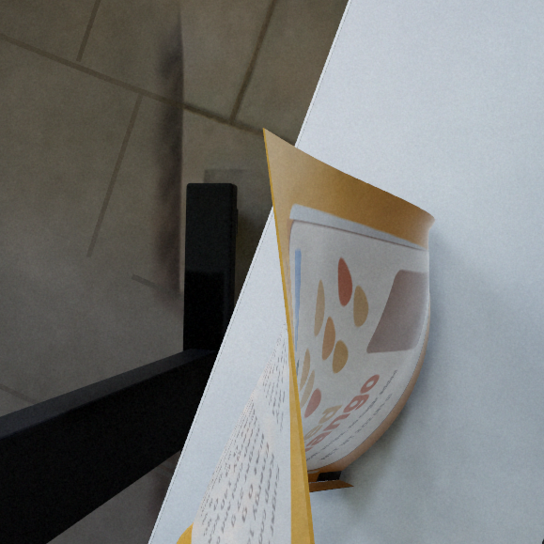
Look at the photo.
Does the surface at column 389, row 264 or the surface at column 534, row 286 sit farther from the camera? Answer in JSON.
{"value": "surface at column 534, row 286"}

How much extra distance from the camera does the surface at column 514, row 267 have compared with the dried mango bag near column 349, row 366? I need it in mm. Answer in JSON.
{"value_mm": 65}

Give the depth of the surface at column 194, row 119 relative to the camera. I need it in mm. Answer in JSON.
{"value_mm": 1142}

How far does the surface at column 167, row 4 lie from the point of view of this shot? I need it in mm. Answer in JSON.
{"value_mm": 1150}

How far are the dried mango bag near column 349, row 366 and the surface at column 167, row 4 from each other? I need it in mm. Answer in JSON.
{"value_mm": 1066}

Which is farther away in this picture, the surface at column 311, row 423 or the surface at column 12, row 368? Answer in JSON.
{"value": "surface at column 12, row 368"}

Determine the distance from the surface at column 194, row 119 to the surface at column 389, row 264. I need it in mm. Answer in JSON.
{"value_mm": 970}

